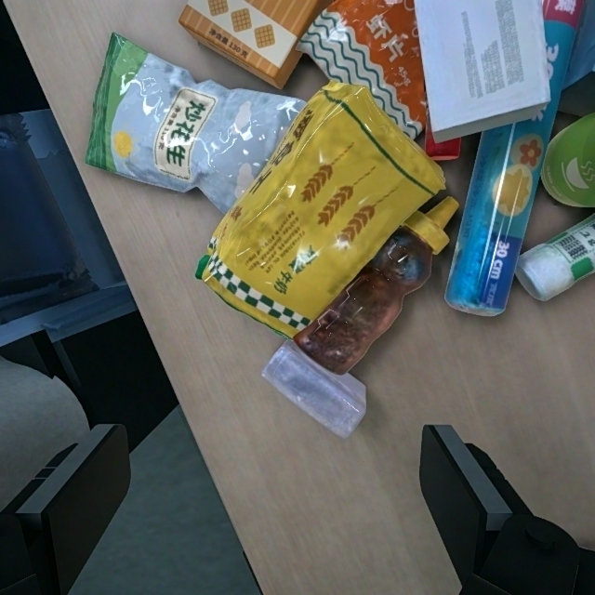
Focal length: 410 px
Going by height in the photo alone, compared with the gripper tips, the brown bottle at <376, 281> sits higher.
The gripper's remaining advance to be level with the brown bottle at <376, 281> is 7 inches.
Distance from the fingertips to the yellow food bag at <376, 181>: 7 inches.
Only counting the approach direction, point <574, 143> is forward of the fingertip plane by 7 inches.
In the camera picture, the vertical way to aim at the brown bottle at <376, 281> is up.
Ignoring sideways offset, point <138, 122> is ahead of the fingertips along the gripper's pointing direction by 9 inches.
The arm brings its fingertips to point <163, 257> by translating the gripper 5 inches left, 1 inch up and 10 inches forward.
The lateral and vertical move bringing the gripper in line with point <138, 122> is 5 inches left and 5 inches up.
